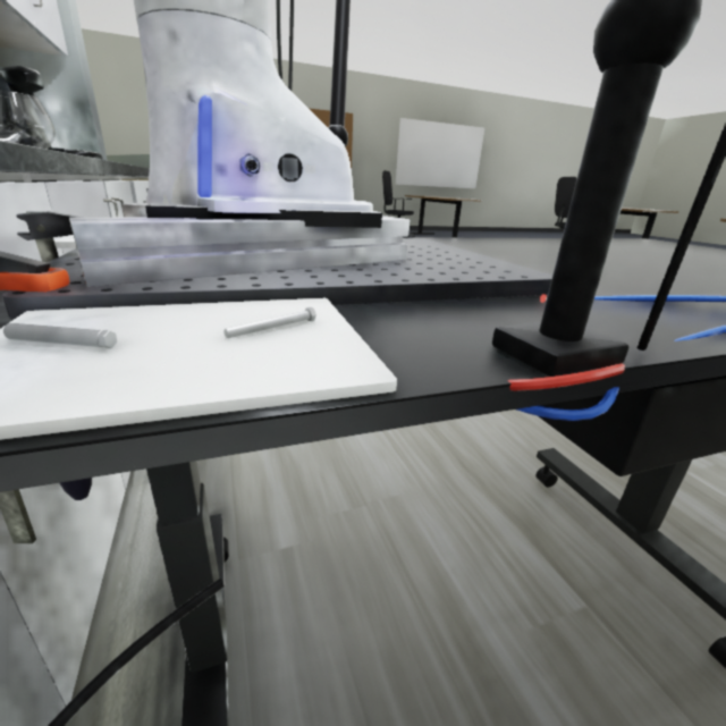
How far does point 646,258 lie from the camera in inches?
25.89

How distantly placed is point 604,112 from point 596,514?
4.067 feet

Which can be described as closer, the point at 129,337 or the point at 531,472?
the point at 129,337

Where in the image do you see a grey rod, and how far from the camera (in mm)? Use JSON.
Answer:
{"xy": [85, 336], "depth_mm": 199}

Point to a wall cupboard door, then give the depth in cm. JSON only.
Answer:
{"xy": [56, 36], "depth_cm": 168.2}

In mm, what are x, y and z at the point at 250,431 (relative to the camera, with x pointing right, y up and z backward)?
(-47, -29, -163)

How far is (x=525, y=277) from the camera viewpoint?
379mm

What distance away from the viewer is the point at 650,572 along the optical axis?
96.6cm

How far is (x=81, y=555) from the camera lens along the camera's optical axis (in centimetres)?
66.9

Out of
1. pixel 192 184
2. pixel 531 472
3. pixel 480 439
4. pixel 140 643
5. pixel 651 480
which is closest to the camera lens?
pixel 140 643

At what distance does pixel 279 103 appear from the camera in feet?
1.11

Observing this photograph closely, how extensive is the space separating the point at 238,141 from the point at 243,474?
1.07 m

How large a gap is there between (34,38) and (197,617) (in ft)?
7.44

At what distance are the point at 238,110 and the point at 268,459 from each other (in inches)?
44.18

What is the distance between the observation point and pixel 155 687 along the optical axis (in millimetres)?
699

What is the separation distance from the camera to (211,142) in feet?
1.05

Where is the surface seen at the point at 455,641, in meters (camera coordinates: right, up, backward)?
(0.189, -0.569, -0.796)

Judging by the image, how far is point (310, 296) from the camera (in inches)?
12.17

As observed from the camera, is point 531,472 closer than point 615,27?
No
